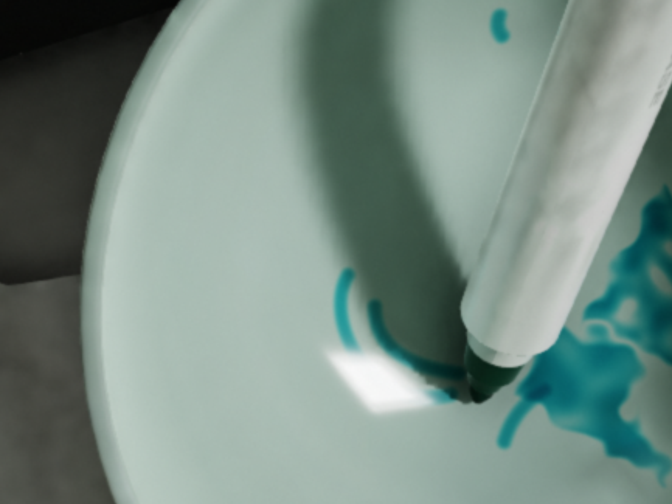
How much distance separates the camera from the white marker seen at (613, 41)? I'd estimate 24.9 cm.
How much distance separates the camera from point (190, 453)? I'd estimate 28.4 cm.
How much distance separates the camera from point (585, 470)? I'd estimate 31.8 cm.
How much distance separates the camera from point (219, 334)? I'd estimate 29.8 cm.
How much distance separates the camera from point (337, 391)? I'd estimate 31.2 cm.
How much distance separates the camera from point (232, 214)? I'd estimate 29.8 cm.
